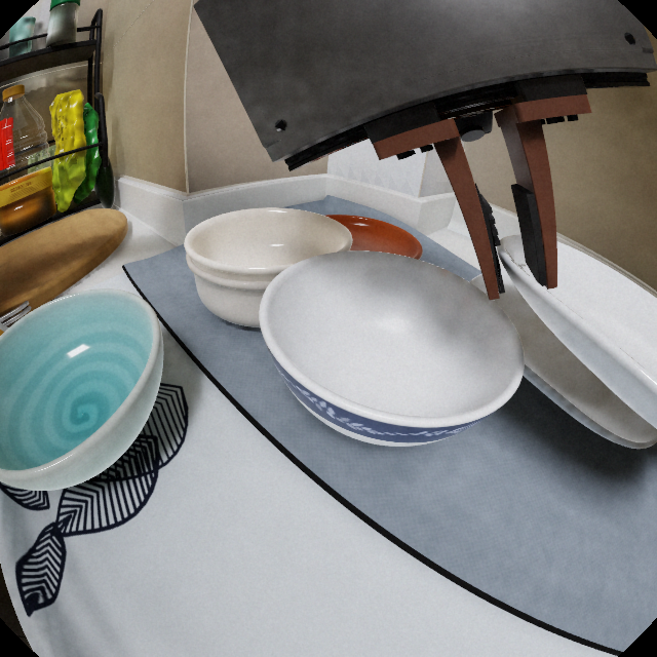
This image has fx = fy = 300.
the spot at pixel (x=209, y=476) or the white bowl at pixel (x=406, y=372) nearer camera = the spot at pixel (x=209, y=476)
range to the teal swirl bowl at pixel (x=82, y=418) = 11.6 centimetres
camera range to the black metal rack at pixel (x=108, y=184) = 37.6 centimetres
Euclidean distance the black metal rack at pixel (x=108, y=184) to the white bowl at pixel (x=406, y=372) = 54.0 centimetres
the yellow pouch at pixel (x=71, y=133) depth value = 28.1 centimetres
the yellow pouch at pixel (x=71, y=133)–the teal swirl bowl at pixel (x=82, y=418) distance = 48.2 centimetres
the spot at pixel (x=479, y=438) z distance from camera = 14.2 centimetres
